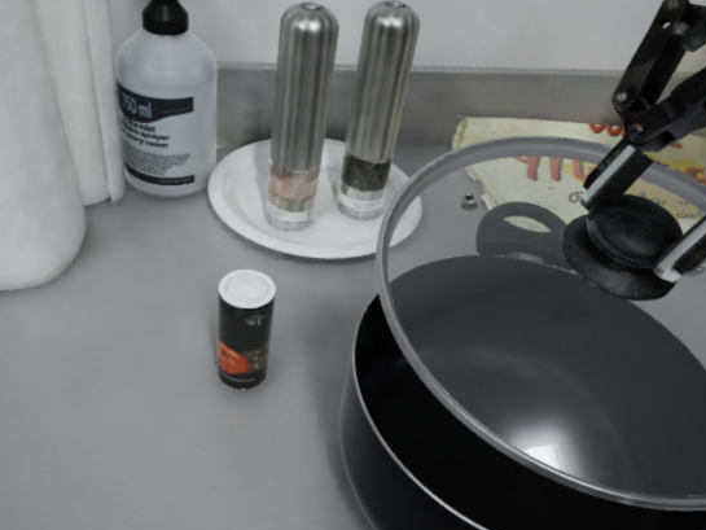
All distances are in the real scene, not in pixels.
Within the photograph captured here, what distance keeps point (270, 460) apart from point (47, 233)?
0.27m

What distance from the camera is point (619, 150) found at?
0.33 m

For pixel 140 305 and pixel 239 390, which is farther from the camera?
pixel 140 305

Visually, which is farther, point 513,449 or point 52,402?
point 52,402

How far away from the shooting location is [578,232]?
34.5 centimetres

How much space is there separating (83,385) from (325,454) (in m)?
0.19

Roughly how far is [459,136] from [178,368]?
0.50 meters

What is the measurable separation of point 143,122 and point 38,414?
29.5 centimetres

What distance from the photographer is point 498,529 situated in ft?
1.47

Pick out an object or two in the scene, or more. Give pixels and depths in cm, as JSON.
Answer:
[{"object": "steel grinder", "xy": [368, 184], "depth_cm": 67.2}, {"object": "small spice jar", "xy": [248, 337], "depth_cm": 46.6}, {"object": "spray bottle", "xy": [179, 104], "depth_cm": 61.5}]

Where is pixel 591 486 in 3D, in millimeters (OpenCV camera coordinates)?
(100, 93, 278)

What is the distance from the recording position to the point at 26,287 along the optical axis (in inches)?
21.80

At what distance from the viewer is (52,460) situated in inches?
17.18

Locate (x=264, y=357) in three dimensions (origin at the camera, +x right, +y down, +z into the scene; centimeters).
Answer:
(-6.7, 7.0, 49.3)

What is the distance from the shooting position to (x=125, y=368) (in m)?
0.51

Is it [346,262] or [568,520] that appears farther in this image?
[346,262]

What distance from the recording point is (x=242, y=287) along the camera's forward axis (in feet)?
1.52

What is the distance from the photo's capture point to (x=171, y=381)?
50.2 cm
